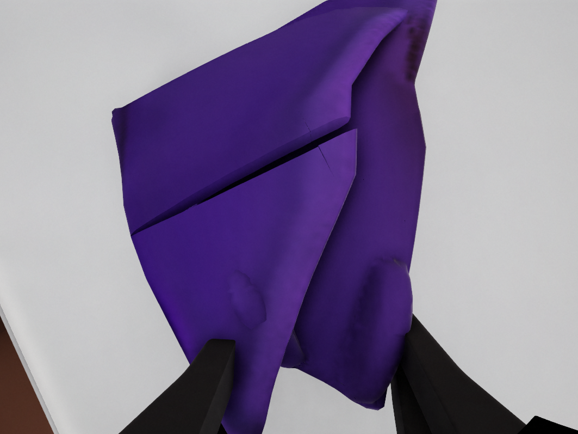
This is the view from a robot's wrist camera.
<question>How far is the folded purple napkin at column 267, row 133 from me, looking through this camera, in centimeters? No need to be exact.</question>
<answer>approx. 12 centimeters</answer>
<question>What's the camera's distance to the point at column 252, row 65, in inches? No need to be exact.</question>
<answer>approx. 6 inches</answer>
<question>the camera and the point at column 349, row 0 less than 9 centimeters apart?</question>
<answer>no</answer>
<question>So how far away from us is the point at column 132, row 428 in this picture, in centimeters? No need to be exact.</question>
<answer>approx. 8 centimeters</answer>
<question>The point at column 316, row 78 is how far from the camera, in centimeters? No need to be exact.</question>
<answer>approx. 12 centimeters</answer>
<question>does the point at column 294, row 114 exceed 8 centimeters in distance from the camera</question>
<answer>yes</answer>
